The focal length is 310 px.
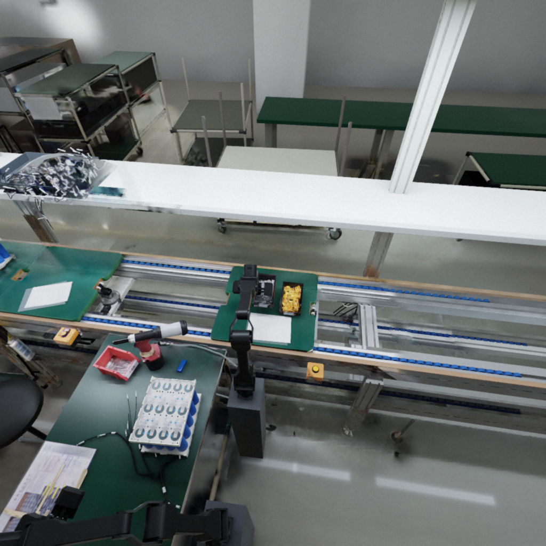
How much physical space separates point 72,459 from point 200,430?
471 mm

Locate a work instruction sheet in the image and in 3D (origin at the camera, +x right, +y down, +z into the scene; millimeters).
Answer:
[86,455], at (-704, 685, 1166)

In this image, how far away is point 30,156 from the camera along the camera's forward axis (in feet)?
5.066

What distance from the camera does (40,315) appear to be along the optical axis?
5.126 feet

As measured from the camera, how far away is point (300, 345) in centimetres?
144.4

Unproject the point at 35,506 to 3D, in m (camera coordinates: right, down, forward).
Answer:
(-0.809, 0.798, 1.057)

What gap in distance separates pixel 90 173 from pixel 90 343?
840mm

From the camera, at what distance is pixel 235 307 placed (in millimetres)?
1595

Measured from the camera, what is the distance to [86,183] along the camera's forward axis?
1353mm

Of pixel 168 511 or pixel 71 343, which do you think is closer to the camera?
pixel 168 511

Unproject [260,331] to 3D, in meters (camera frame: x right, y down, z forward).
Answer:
(-0.060, 0.282, 1.494)

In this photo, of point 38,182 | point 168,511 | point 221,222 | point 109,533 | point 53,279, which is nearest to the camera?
point 109,533

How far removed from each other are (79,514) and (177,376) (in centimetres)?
53.9

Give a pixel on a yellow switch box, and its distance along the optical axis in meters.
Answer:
[71, 334], 1.493 meters

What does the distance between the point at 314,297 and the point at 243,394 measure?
621 millimetres

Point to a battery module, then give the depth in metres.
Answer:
[162,401], 1.160 metres

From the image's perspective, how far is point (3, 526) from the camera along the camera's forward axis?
3.350 feet

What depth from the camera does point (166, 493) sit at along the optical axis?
1086 millimetres

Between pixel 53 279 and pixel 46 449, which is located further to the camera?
pixel 53 279

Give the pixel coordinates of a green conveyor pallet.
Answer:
(90, 265)

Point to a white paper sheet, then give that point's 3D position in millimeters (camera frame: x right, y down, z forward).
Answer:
[56,298], at (-1146, 134, 1637)

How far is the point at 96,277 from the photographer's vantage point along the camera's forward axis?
1.744m
